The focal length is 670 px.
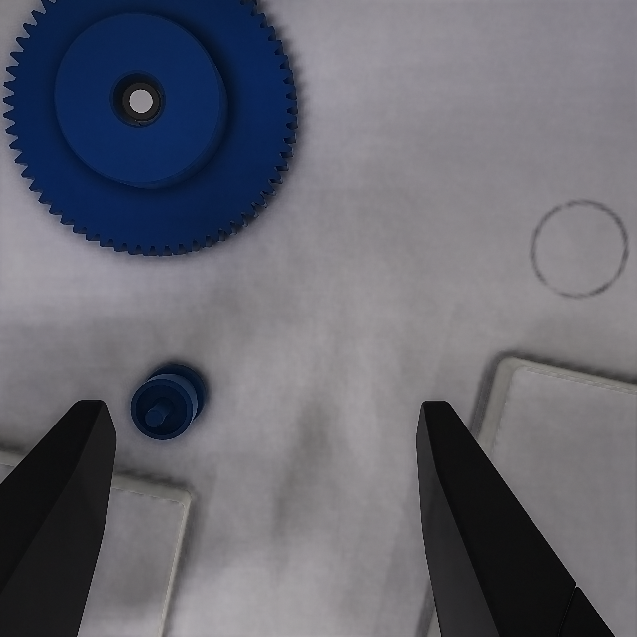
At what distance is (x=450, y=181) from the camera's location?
0.504ft

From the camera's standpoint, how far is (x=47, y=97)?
142mm

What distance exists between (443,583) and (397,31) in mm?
116

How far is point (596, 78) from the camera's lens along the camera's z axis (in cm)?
15.1

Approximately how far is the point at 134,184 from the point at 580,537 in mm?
123

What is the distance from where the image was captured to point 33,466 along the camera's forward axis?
9.0cm

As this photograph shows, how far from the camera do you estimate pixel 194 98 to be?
132mm

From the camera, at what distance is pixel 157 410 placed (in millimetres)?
137

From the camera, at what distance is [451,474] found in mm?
89

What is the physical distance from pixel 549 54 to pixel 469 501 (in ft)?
0.363

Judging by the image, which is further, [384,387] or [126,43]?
[384,387]

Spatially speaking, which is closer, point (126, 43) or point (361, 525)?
point (126, 43)

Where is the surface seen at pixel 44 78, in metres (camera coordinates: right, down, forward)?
(-0.058, -0.051, 0.141)

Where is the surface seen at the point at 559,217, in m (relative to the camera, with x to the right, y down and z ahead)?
(0.056, -0.023, 0.155)

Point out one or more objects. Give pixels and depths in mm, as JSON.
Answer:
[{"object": "blue cylinder", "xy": [165, 388], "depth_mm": 145}]

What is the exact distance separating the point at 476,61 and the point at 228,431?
10.3 cm

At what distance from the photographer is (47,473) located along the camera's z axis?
0.089 meters
